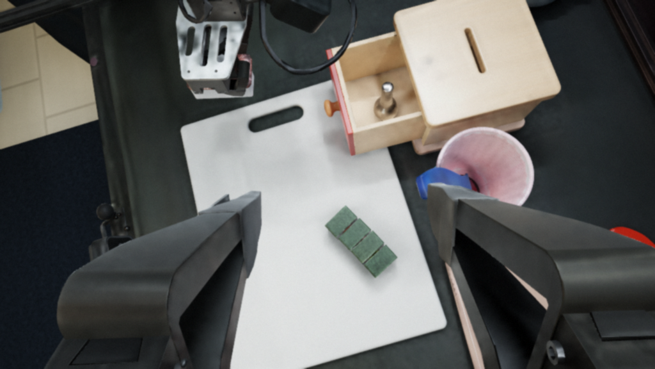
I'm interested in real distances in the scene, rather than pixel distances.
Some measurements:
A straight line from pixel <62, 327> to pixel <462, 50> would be 18.3 inches long.
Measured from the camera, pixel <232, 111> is 22.9 inches away.
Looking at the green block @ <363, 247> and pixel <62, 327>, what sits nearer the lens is pixel <62, 327>.
